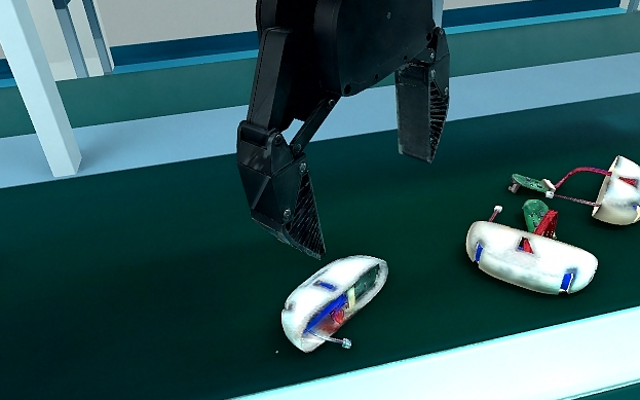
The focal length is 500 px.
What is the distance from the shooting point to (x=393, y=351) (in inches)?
13.53

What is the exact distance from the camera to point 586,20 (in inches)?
38.69

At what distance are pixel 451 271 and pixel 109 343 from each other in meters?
0.265

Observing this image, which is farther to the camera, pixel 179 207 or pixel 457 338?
pixel 179 207

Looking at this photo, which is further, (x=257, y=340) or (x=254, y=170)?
(x=257, y=340)

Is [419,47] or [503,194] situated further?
[503,194]

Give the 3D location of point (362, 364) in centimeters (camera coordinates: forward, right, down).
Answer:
(33.6, 2.8, 11.0)

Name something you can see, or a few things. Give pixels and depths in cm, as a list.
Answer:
- green circuit board (524,180): 49.1 cm
- white shell (302,315): 33.7 cm
- flat cable (553,221): 41.3 cm

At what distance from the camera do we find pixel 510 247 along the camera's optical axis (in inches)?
15.29

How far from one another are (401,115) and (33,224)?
0.374 metres

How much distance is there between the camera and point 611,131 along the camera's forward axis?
23.34 inches

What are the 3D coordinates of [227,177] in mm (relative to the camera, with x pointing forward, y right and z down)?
(544, -100, -25)

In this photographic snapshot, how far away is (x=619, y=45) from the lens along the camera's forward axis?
2.787ft

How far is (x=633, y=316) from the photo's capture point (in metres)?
0.362

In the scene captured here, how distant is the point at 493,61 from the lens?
81.5 centimetres

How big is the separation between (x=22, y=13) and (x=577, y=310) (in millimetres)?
549

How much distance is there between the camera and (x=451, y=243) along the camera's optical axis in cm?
43.6

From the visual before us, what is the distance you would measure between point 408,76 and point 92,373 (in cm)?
28.6
